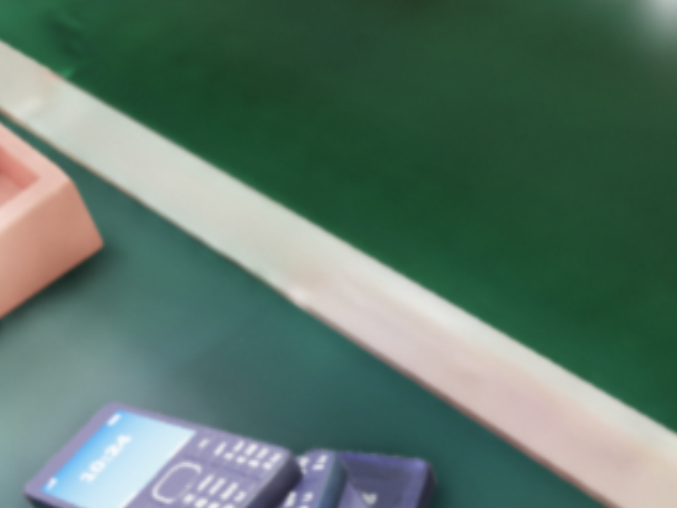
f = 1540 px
whats closer to the camera the purple-blue phone seen at [128, 456] or the point at [600, 14]
purple-blue phone seen at [128, 456]
Say the depth of the point at [153, 35]. Answer in m. Number only.
0.899
Range to the point at [249, 242] (m)? Number only.
0.717
Checking: how far is the point at [142, 96] from my camera right now (m)? Number only.
0.853
Find the distance between the point at [270, 251] and the camera. Answer in m. Number only.
0.708
Quick one: depth of the point at [302, 429] (m)? Number only.
0.626
I want to know how far the point at [206, 279] is from the camera. Answer in m. Number only.
0.714
